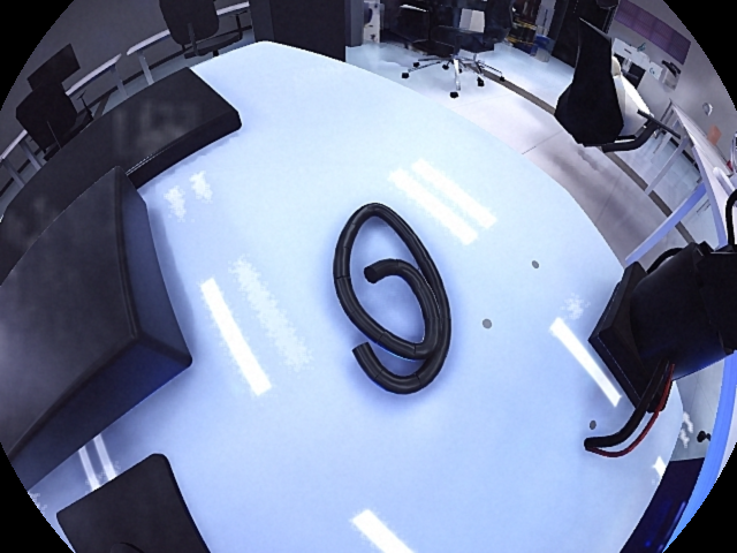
> Checking: how far is the black box at pixel <74, 289> from the spot at <574, 362>? Use a full sentence.
In the real scene, the black box at pixel <74, 289> and the spot at <574, 362> are separated by 25.1 cm, point to point.
> Check which of the spot at <574, 362> and the black box at pixel <74, 289> is farther from the camera. Use a full sentence.
Of the spot at <574, 362> and the black box at pixel <74, 289>, the one with the larger depth is the spot at <574, 362>.
> Tell me the distance between the camera and the spot at <267, 528>. Use a full sentence.
The picture puts the spot at <267, 528> at a depth of 7.7 cm.
> From the camera, how far is the spot at <494, 213>? Use a full sentence.
The distance from the camera to the spot at <494, 213> is 16.0 cm.
> From the camera's point of view, is the spot at <273, 381> more than 9 cm away?
Yes
